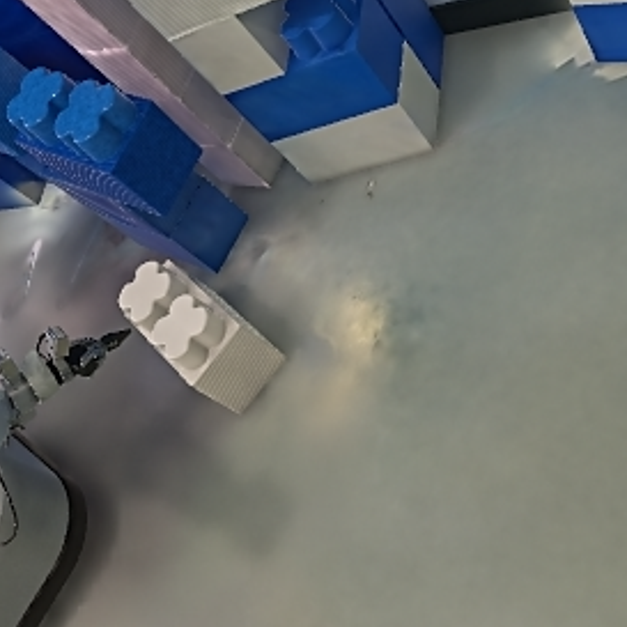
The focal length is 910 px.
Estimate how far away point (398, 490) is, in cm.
158.3
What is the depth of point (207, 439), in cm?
185.7
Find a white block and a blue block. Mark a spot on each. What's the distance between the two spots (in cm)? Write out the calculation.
White block: pixel (161, 318), depth ~ 173.9 cm
Blue block: pixel (141, 161), depth ~ 159.8 cm
Difference across the image ~ 25.7 cm
Depth difference = 173.9 - 159.8 = 14.1 cm
Distance = sqrt(difference across the image**2 + depth difference**2) = sqrt(25.7**2 + 14.1**2) = 29.3 cm
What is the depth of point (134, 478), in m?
1.926
